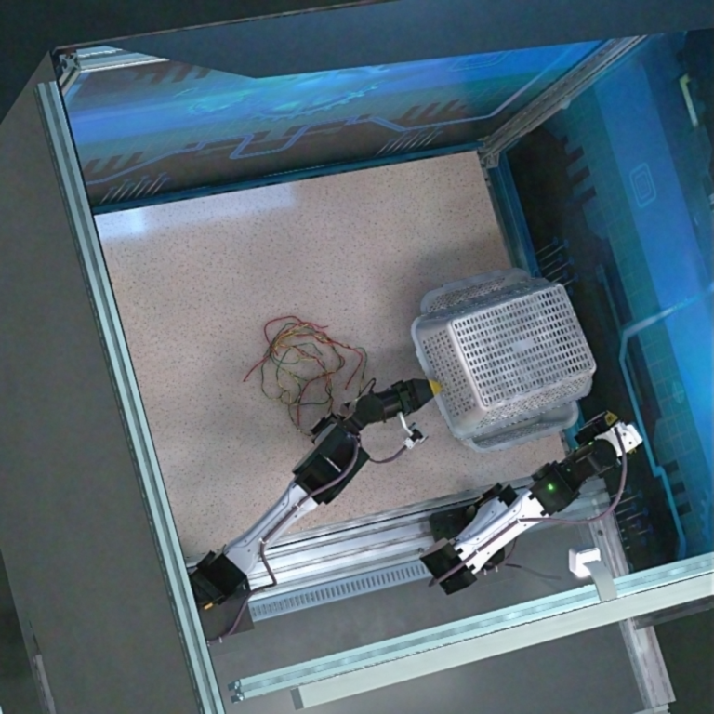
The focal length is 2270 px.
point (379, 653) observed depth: 342 cm
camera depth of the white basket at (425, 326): 453 cm
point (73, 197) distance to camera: 348 cm
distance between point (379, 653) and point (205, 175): 141 cm
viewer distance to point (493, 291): 464 cm
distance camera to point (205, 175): 453 cm
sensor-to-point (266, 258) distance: 460 cm
